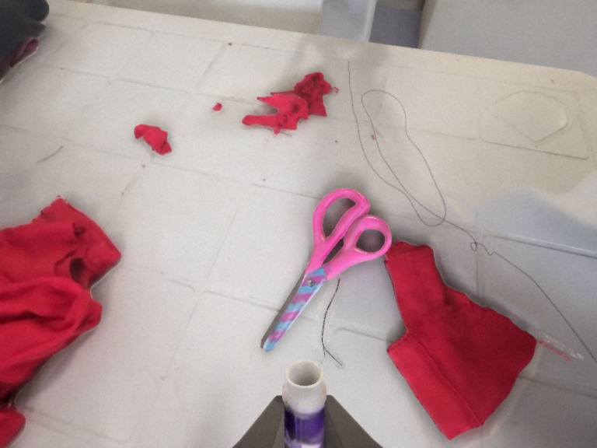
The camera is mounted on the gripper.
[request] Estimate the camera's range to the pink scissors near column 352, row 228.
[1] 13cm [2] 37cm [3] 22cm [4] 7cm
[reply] [3] 22cm
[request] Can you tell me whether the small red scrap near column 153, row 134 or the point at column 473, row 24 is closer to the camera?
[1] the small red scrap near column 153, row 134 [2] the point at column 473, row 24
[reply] [1] the small red scrap near column 153, row 134
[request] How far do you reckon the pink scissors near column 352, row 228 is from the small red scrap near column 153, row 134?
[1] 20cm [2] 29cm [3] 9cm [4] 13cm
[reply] [1] 20cm
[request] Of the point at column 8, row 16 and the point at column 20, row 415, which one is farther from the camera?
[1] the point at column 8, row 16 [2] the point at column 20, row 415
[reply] [1] the point at column 8, row 16
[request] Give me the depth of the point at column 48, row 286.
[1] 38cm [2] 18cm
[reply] [2] 18cm
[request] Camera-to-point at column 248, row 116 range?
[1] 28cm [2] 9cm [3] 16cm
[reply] [1] 28cm
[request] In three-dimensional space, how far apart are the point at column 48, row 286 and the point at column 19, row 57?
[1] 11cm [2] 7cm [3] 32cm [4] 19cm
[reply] [3] 32cm
